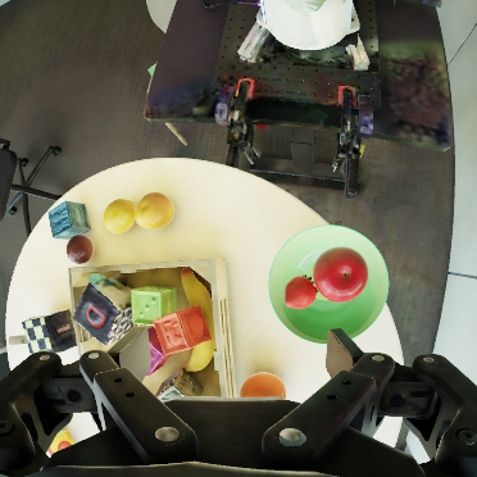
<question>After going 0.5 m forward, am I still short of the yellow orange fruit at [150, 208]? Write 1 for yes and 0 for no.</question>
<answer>0</answer>
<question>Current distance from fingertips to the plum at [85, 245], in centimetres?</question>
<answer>Approximately 44.9 cm.</answer>
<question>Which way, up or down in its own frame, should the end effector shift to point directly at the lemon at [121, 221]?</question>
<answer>Up.</answer>
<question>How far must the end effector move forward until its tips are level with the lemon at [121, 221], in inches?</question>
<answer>Approximately 12.7 in.</answer>
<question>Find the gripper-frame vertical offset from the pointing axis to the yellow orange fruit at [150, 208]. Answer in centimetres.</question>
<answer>9.0 cm up.</answer>
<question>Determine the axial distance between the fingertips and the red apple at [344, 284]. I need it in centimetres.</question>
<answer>Approximately 21.6 cm.</answer>
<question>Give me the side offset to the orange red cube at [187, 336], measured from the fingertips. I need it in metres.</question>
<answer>0.078 m to the left.</answer>
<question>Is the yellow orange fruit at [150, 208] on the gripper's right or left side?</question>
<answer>Left.</answer>
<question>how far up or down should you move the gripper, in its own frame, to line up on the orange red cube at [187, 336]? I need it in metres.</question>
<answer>0.089 m down.</answer>
